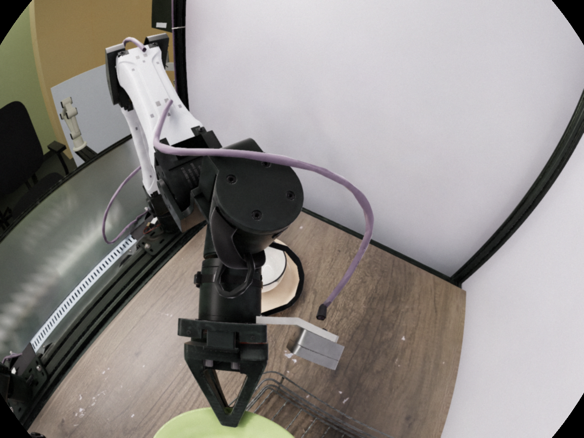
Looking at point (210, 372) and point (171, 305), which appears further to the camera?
point (171, 305)

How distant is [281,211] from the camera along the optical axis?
0.458ft

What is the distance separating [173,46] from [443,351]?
43.28 inches

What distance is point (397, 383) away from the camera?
1.151 feet

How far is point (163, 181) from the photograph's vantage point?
0.199 meters

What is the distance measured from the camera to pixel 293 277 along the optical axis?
1.600ft

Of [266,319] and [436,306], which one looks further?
[436,306]

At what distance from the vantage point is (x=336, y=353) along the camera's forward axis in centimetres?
16.4

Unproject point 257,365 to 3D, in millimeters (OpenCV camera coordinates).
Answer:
(-27, 112, 154)

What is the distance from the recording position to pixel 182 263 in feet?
1.593

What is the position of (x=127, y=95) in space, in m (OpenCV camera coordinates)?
(-0.254, -0.191, 0.264)

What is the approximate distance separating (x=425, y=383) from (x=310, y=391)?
0.247 m

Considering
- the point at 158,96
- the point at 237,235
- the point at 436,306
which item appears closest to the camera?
the point at 237,235

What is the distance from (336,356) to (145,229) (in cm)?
55.4

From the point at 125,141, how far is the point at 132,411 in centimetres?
102.9

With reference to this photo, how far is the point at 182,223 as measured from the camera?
201mm

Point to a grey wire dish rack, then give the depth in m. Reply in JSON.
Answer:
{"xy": [321, 410], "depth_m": 0.258}

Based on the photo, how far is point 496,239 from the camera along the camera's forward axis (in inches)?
16.60
